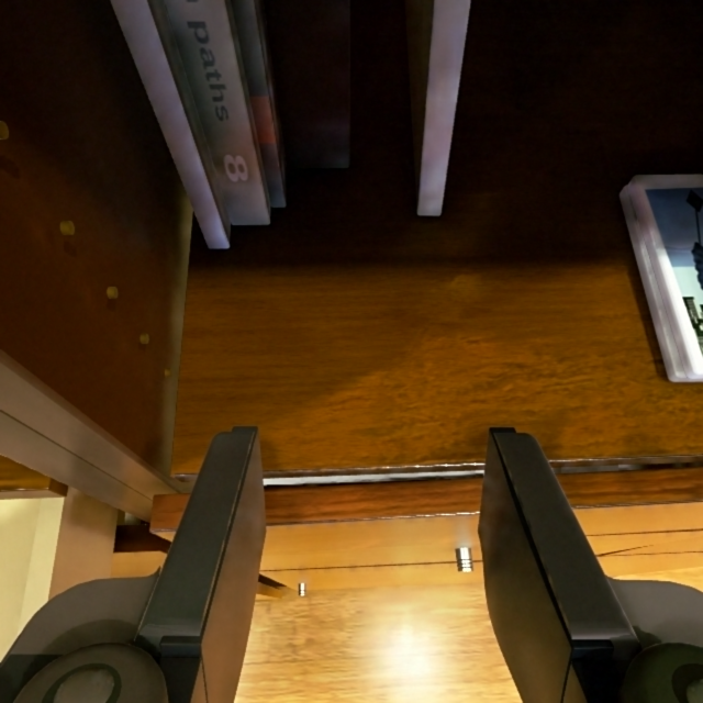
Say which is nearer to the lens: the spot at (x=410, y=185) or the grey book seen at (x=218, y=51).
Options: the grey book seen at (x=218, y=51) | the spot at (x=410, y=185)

the grey book seen at (x=218, y=51)

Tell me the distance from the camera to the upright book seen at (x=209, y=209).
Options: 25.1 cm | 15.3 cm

25.1 cm

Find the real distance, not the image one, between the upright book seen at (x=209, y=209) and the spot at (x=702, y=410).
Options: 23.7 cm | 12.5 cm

23.7 cm

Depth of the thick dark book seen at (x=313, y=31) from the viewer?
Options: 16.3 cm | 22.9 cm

22.9 cm

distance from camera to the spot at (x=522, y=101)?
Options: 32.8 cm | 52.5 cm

32.8 cm

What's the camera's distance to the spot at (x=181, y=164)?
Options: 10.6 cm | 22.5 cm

22.5 cm

